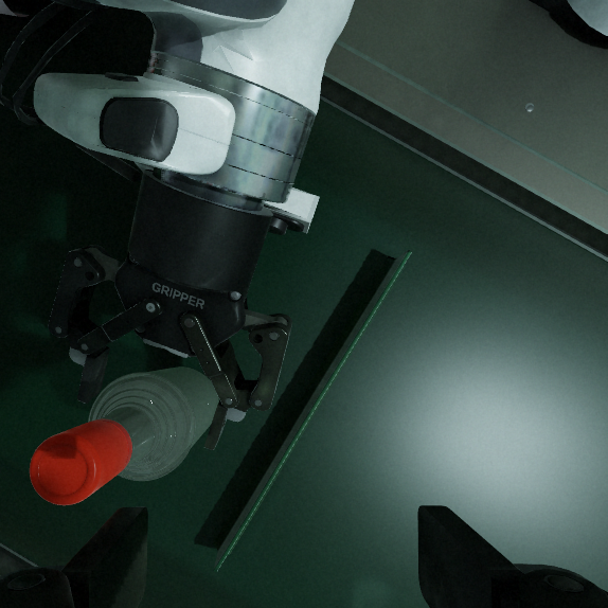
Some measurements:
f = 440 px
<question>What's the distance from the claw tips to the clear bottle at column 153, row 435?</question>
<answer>approx 150 millimeters</answer>
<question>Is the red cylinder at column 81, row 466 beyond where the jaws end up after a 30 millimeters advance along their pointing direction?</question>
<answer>Yes.</answer>
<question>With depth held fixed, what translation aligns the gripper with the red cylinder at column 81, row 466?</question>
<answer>It needs 79 millimeters to the left and 5 millimeters up.</answer>
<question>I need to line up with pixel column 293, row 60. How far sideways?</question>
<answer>Close to 7 millimeters to the right.</answer>
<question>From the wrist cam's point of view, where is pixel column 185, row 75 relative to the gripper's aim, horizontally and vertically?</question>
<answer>40 millimeters to the left and 171 millimeters up, then it's aligned.</answer>
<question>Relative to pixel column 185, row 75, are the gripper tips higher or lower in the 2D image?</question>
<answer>The gripper tips are lower in the 2D image.</answer>
